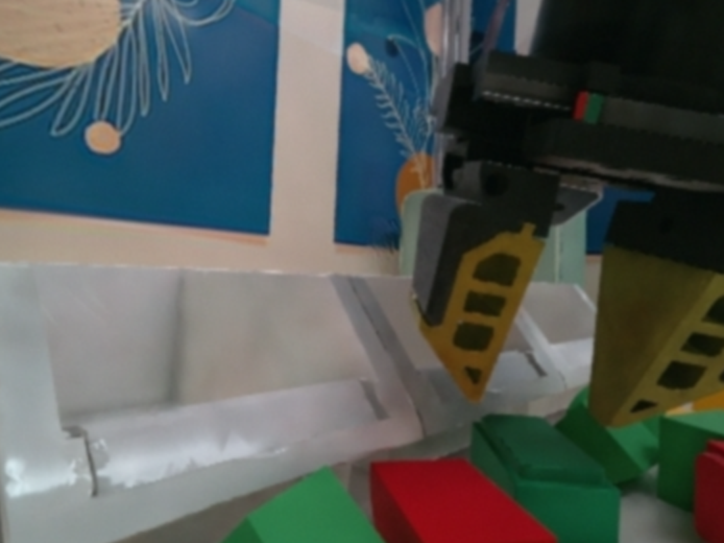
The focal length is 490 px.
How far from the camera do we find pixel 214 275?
25.5 cm

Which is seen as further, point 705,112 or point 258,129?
point 258,129

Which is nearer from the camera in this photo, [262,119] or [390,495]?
[390,495]

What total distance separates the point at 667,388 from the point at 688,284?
0.033 metres

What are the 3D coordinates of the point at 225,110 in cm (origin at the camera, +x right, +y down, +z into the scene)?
(-18.1, -21.3, 62.9)

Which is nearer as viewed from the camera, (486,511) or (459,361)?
(486,511)

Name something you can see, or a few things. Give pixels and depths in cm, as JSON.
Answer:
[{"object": "white bin", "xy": [79, 392], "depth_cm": 24.4}]

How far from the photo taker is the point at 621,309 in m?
0.164

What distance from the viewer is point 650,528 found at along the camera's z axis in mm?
173

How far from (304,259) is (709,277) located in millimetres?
630

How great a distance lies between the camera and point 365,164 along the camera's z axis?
82.4 centimetres

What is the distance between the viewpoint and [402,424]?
16.5cm

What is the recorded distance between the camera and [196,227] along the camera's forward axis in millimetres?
605

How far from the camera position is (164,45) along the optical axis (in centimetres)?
56.7

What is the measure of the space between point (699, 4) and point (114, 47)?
1.885ft

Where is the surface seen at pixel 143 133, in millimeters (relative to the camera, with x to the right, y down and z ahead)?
(-256, -161, 552)

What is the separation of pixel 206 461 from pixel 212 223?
53.6 centimetres

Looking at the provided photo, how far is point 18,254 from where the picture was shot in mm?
467
